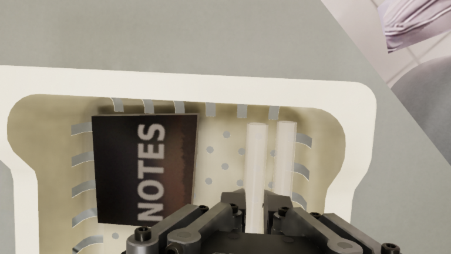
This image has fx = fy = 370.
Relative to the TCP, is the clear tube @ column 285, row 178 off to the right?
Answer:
Yes.
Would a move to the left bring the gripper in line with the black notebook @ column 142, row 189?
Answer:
Yes.
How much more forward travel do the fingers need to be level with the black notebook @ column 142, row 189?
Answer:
1.1cm.
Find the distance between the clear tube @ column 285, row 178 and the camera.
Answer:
24.1cm.
